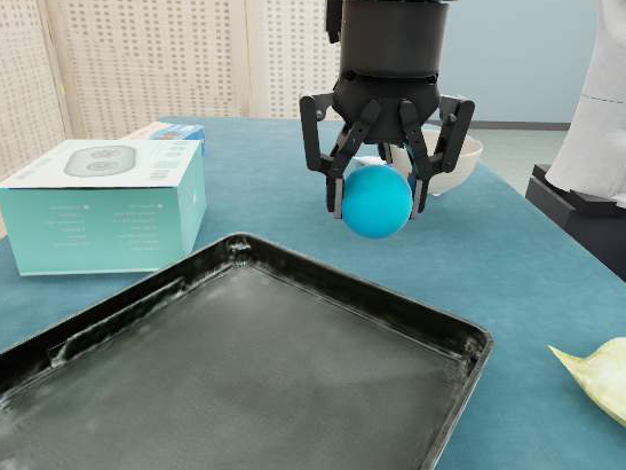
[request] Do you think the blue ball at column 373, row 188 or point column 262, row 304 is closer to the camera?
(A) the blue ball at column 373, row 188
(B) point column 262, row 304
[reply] (A)
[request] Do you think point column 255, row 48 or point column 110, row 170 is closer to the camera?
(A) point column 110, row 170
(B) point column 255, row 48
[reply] (A)
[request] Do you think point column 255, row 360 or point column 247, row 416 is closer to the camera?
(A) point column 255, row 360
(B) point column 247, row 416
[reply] (B)
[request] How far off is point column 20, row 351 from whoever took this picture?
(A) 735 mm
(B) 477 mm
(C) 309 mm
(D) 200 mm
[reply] (C)
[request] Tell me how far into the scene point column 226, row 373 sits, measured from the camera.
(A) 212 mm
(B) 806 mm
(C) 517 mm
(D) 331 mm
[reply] (D)
